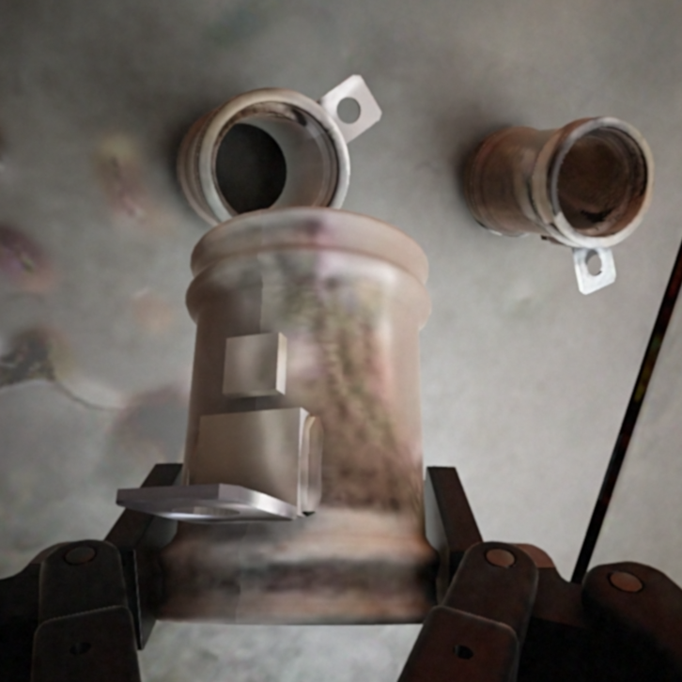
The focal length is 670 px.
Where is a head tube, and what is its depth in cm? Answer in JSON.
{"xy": [320, 397], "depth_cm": 12.6}
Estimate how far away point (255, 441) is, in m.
0.121
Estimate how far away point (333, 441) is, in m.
0.124
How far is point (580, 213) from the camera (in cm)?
33.4
